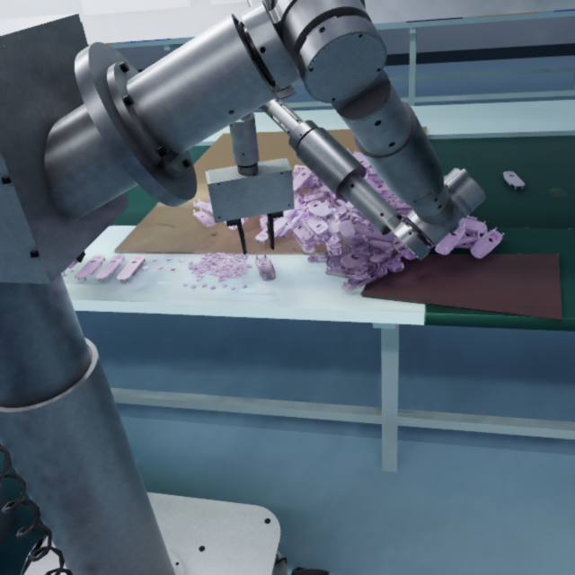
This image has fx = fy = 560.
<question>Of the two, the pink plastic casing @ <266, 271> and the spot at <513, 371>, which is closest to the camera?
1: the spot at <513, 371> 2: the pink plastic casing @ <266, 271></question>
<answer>2</answer>
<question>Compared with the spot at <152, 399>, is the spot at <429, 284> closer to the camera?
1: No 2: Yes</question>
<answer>2</answer>
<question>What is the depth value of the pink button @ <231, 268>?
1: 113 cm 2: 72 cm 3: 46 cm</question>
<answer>1</answer>
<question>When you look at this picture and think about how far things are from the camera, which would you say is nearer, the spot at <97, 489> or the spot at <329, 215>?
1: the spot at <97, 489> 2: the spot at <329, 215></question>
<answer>1</answer>
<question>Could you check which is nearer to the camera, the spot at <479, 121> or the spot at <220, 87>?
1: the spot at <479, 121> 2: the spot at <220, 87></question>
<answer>2</answer>
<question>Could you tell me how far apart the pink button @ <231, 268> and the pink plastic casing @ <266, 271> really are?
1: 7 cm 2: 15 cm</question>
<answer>1</answer>
